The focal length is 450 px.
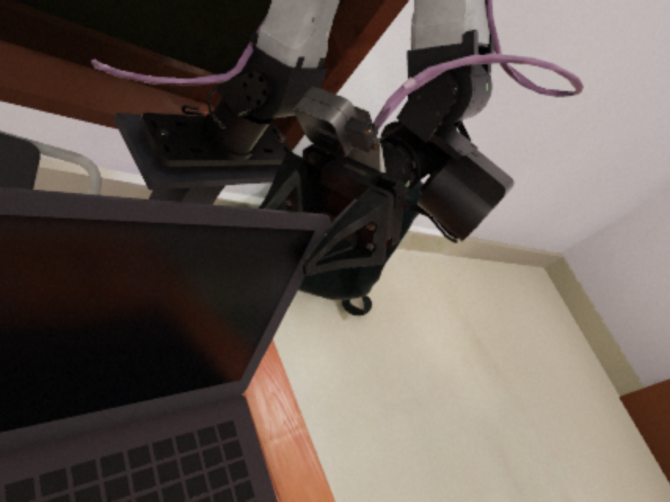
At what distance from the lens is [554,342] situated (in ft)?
6.295

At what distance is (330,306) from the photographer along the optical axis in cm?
123.1

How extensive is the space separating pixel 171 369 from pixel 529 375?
1596 millimetres

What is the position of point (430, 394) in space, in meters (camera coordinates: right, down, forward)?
(0.272, 0.407, 1.276)

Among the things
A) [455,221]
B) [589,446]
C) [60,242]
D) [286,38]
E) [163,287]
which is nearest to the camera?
[60,242]

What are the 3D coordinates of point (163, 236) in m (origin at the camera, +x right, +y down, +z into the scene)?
(-0.098, -0.009, 0.261)

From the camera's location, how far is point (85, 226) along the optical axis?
23.1cm

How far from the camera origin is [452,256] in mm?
1801

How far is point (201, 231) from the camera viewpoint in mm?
274

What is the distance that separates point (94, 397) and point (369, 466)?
2.764 ft

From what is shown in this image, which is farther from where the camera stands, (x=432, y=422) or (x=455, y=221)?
(x=432, y=422)

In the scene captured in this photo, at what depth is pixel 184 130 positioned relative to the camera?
20.71 inches

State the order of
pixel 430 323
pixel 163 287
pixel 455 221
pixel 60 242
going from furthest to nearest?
pixel 430 323 → pixel 455 221 → pixel 163 287 → pixel 60 242

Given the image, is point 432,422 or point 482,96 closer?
point 482,96

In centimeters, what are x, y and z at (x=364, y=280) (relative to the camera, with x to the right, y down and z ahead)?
(7.9, 7.6, 118.2)

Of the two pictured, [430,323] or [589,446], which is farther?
[589,446]

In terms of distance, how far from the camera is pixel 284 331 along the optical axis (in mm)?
1091

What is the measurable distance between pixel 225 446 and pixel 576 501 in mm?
1464

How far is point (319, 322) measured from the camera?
1175 mm

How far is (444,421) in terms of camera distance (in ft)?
4.101

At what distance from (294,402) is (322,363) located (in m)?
0.644

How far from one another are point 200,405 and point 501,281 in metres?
1.755

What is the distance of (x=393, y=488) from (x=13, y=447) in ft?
2.959
